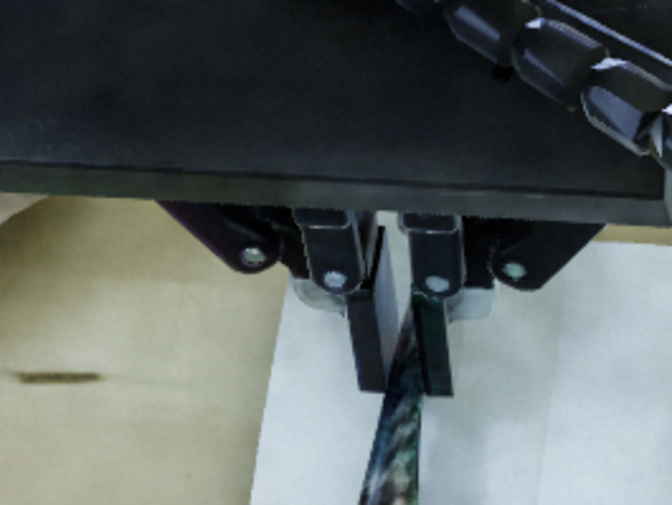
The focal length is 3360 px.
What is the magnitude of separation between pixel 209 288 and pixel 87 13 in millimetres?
242

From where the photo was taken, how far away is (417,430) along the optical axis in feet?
2.542

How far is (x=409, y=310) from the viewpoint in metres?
0.794

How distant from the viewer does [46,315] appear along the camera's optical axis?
840mm

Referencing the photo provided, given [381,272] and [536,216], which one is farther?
[381,272]

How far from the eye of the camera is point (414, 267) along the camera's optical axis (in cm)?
74.4

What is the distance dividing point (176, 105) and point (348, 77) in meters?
0.031

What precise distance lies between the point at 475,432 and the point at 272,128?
0.751 ft

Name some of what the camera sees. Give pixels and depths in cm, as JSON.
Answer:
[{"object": "long thin strip", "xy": [389, 498], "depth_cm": 76.7}]

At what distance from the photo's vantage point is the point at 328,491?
79.7 cm

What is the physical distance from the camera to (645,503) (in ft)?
2.652

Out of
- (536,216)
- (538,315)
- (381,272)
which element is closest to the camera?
(536,216)

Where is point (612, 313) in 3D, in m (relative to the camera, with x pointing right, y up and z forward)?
(0.069, -0.015, 0.844)

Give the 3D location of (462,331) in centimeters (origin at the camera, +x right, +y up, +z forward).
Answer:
(3.0, -1.8, 79.0)

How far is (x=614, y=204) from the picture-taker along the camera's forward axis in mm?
590

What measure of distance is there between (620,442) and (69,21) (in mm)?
254

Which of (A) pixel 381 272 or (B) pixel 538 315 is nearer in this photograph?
(A) pixel 381 272

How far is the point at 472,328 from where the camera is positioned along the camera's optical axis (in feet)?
2.726
